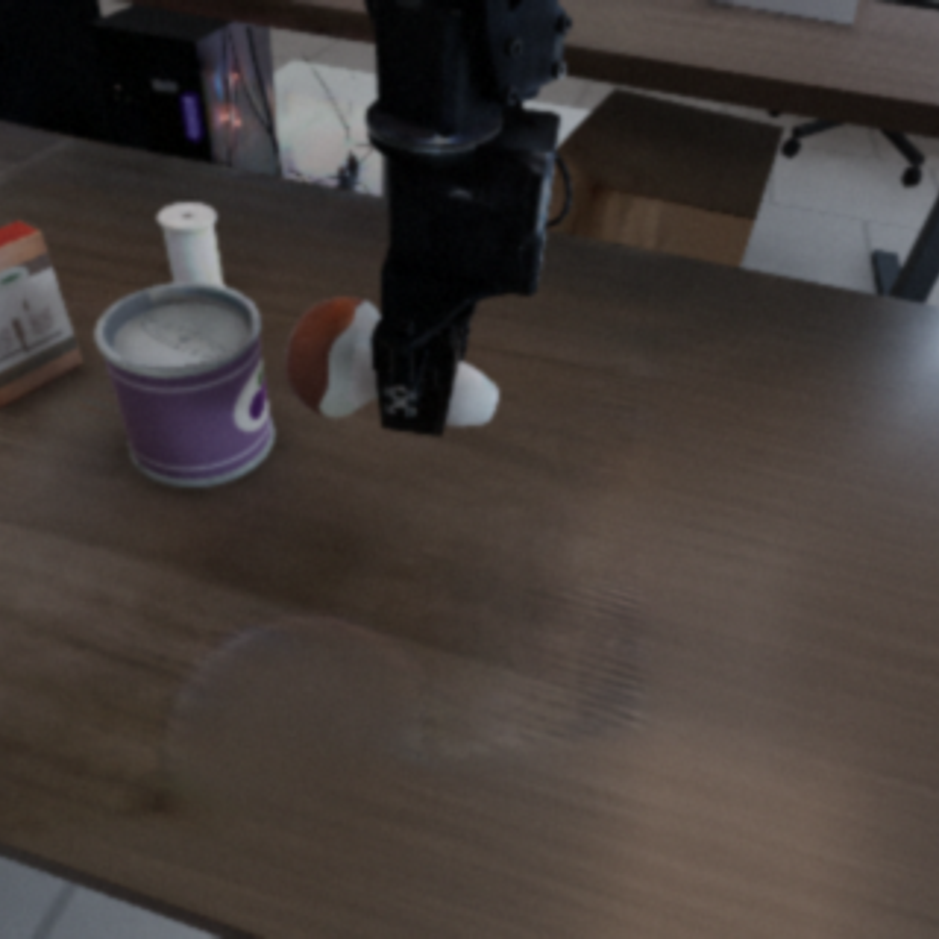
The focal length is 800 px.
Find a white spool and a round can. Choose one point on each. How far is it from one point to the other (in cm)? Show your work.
White spool: pixel (192, 245), depth: about 41.4 cm
Round can: pixel (224, 426), depth: about 32.6 cm
Offset in the image plane: about 10.8 cm
Depth offset = 41.4 - 32.6 = 8.8 cm
Total distance = sqrt(offset in the image plane^2 + depth offset^2) = sqrt(10.8^2 + 8.8^2) = 13.9 cm
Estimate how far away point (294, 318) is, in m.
0.44
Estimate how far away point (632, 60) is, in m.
0.40
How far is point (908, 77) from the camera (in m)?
0.40
